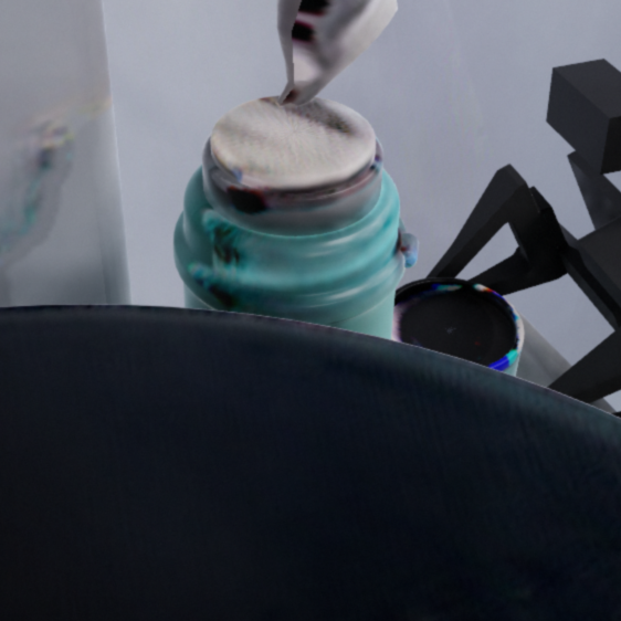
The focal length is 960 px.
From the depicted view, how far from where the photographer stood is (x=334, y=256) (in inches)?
10.01

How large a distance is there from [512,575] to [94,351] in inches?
4.34

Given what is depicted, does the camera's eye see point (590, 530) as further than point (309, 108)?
No

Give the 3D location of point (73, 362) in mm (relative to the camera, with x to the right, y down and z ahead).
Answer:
(-58, 13, 235)

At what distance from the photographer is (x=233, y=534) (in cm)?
24.0

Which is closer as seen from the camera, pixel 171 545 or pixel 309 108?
pixel 171 545

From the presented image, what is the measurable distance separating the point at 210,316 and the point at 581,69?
208mm

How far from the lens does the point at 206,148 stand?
0.867 ft

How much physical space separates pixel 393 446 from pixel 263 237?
0.211ft

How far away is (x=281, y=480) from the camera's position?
237 mm

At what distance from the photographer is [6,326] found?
9.13 inches

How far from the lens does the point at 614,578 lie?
0.708 ft

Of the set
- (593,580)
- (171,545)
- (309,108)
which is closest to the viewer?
(593,580)

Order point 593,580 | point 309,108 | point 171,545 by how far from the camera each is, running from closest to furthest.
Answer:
point 593,580
point 171,545
point 309,108

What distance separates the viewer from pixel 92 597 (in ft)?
0.790

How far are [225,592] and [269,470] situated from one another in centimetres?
3.2

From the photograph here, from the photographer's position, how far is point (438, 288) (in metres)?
0.449

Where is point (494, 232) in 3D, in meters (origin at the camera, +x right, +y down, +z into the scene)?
(0.086, -0.037, 0.449)

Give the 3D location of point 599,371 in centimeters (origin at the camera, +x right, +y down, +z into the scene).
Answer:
(11.0, 2.3, 37.3)

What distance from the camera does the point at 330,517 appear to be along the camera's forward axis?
0.236 meters

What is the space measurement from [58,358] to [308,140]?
0.088m

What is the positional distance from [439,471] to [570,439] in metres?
0.031

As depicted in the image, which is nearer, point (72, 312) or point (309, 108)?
point (72, 312)
